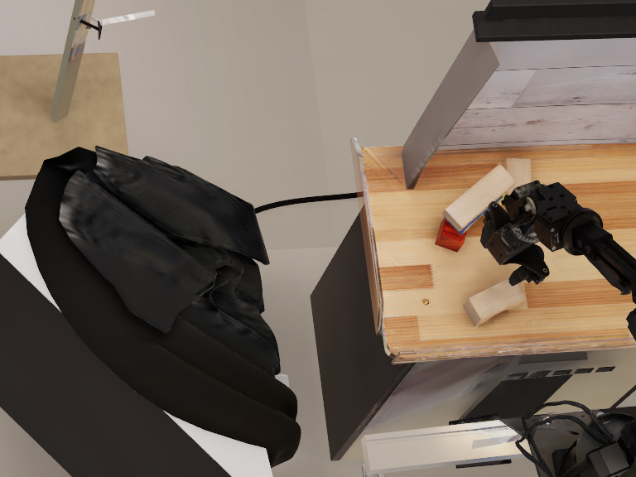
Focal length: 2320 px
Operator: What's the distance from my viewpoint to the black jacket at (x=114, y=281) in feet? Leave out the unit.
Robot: 8.4
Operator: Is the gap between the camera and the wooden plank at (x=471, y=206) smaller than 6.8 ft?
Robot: no
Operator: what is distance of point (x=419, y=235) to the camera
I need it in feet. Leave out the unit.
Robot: 8.8
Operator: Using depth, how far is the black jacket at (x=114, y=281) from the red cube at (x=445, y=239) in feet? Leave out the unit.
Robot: 1.3
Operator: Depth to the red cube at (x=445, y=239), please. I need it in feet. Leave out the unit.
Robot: 8.7
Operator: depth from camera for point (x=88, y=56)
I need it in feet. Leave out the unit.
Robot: 10.6
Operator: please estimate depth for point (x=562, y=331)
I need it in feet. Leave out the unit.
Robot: 8.7
